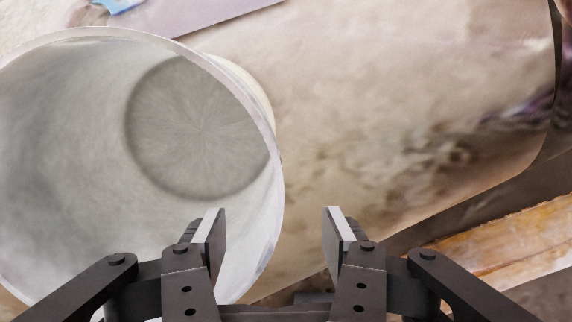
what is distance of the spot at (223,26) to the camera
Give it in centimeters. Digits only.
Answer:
37.3
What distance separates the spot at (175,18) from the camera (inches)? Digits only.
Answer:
14.6
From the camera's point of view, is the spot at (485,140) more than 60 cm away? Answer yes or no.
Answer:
No
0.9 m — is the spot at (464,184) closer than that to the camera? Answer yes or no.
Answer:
Yes
